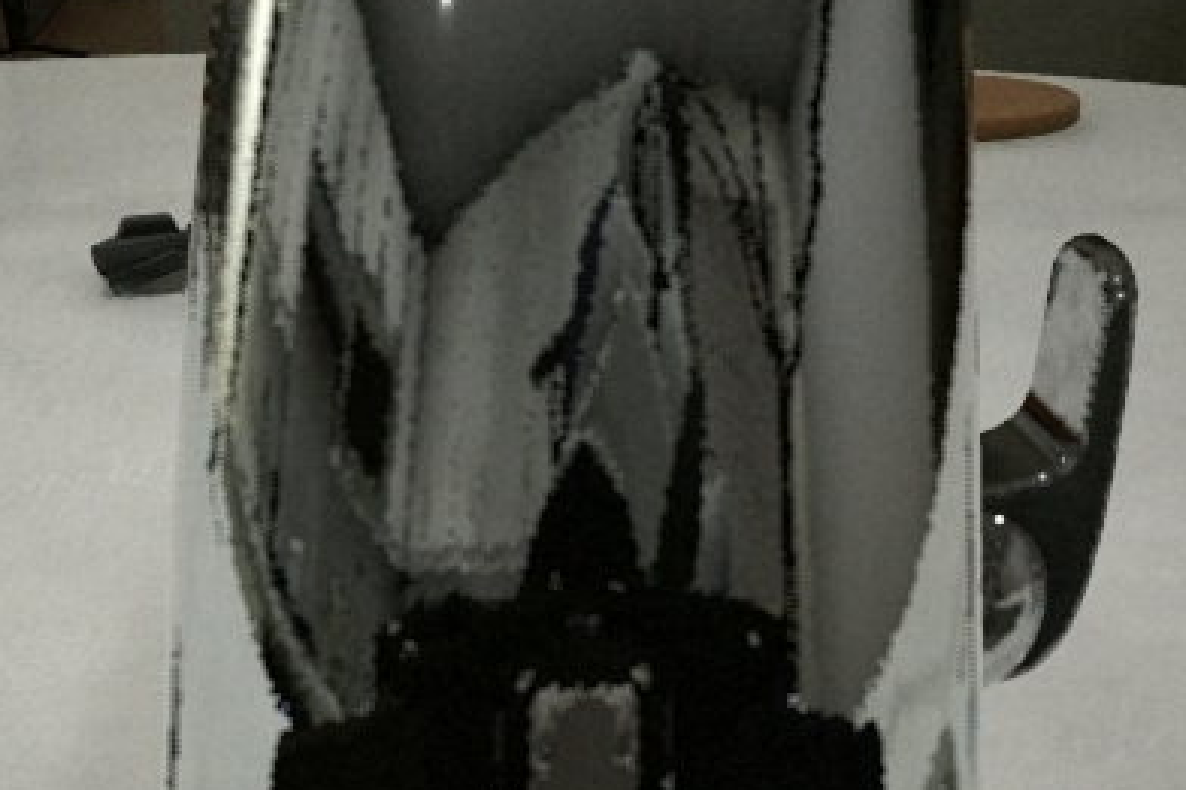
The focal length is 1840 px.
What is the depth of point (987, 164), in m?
0.962
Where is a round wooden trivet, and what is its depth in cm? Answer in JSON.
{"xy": [1015, 113], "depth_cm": 102.4}
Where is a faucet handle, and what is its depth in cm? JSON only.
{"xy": [1027, 576], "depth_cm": 31.1}
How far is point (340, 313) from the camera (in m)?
0.065
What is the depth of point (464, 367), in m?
0.063
